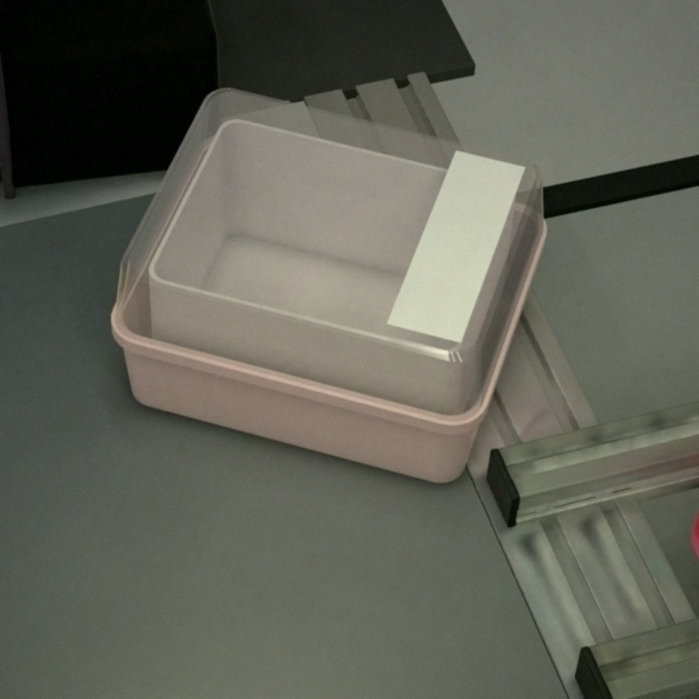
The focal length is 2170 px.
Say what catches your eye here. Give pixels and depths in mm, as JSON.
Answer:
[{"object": "small pink box", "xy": [263, 294], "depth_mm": 961}]

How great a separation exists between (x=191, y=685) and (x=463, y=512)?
0.505 ft

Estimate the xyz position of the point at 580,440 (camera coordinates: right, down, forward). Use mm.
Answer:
(107, 42, 1008)

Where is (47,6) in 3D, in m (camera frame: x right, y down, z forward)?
(-0.152, -0.173, 1.092)

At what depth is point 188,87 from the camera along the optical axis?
3.591 feet

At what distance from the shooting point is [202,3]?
1095 mm

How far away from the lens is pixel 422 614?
0.970 meters

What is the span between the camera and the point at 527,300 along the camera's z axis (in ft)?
3.584

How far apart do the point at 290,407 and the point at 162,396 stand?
0.066 m

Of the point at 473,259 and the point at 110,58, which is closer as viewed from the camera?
the point at 473,259

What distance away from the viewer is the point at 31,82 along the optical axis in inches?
42.31

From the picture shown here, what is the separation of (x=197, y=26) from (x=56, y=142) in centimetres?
9.5

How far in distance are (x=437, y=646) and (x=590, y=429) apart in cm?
13.0

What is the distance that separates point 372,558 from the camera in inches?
38.93

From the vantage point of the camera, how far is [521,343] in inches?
42.75

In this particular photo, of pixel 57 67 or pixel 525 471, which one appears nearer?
pixel 525 471

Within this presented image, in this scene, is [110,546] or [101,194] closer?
[110,546]

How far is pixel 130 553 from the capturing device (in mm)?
986
